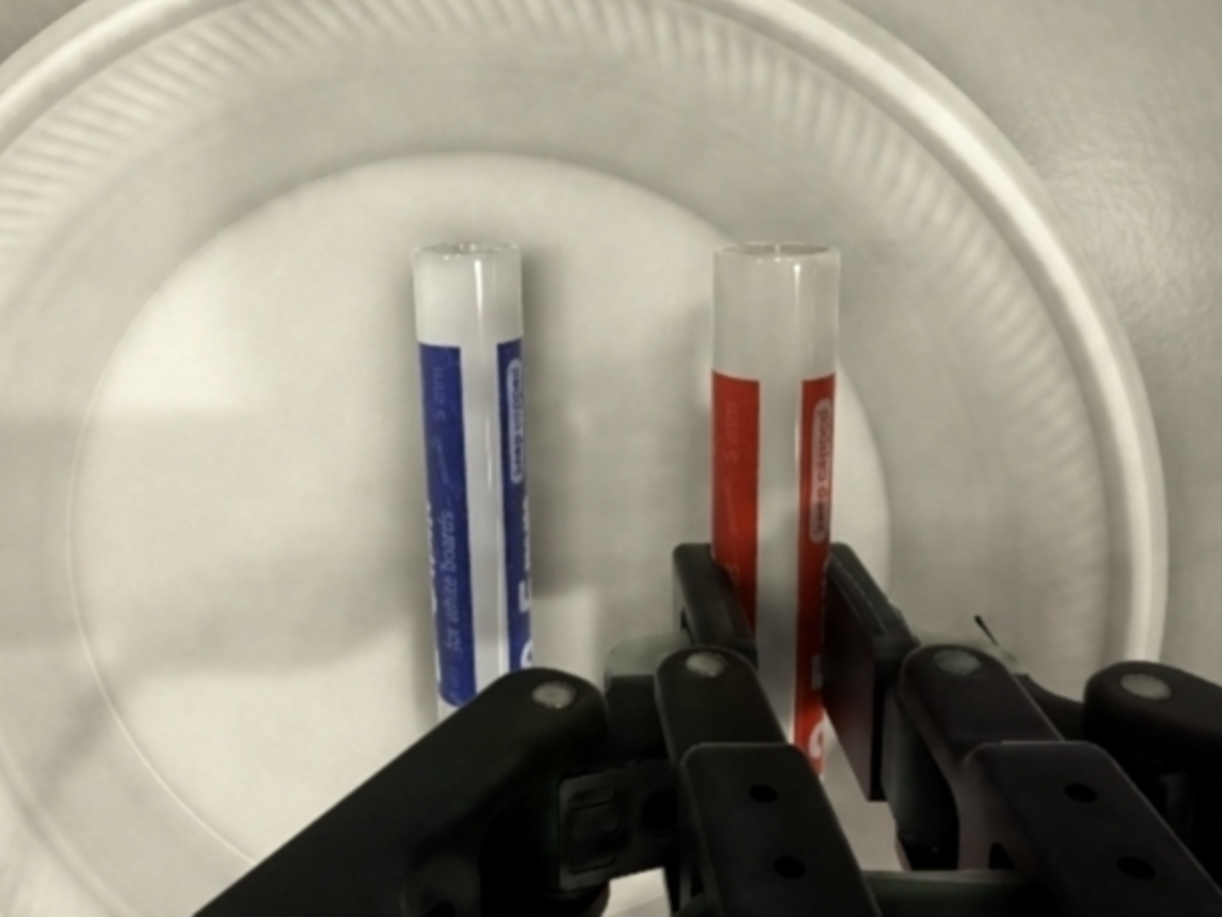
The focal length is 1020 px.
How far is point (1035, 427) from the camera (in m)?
0.162
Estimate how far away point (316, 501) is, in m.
0.189
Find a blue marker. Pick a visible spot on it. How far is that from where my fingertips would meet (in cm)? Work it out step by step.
Where the fingertips would meet: pixel (759, 600), depth ≈ 16.5 cm
Blue marker: pixel (493, 568), depth ≈ 17.2 cm
Forward = object depth - fingertip depth = 17.2 - 16.5 = 0.7 cm
Right of the fingertips ≈ -4.3 cm
Down from the fingertips ≈ -0.4 cm
Total distance = √(forward² + right² + down²) = √(0.7² + (-4.3)² + (-0.4)²) = 4.4 cm
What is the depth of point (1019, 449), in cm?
16.5
